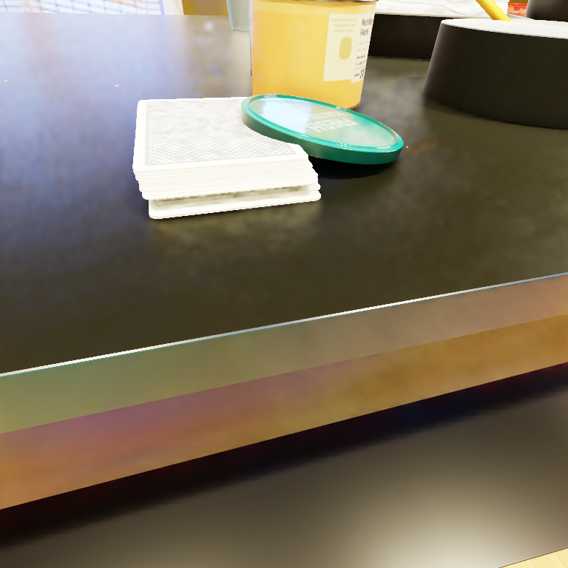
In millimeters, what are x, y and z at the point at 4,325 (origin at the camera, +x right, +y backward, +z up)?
(-73, -85, -11)

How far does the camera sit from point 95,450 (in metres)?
0.135

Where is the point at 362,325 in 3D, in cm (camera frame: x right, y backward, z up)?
(2.3, -9.8, -1.2)

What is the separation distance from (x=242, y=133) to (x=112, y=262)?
86 mm

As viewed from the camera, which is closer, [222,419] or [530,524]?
[222,419]

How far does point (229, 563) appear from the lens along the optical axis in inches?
10.71

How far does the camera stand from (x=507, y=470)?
330 mm

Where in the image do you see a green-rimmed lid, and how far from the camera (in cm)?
(318, 131), 15.8 cm

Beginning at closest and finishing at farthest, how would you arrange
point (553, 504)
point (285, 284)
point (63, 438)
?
1. point (285, 284)
2. point (63, 438)
3. point (553, 504)

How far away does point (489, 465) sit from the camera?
1.094 ft

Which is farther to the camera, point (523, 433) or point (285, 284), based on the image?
point (523, 433)

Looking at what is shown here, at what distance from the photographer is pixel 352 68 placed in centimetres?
21.3

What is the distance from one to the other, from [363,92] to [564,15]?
0.295 m

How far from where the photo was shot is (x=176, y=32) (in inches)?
20.62

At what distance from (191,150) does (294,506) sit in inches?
12.31

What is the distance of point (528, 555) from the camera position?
0.281m

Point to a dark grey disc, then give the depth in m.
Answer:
(527,58), 0.203 m

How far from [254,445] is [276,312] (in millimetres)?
298

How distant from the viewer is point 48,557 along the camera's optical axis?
10.69 inches
